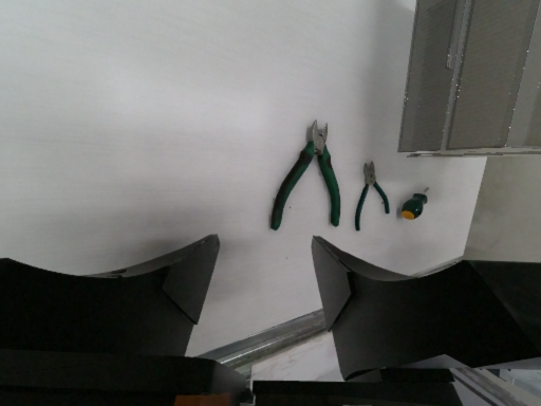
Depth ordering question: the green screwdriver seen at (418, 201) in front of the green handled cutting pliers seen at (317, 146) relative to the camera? no
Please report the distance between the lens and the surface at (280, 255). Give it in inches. 11.2 inches
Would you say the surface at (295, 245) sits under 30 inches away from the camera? yes
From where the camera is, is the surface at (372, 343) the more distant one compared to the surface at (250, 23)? no
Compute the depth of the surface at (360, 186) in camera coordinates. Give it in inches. 13.3 inches
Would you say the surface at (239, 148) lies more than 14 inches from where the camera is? no
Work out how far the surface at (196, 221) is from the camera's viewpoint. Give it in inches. 8.7 inches
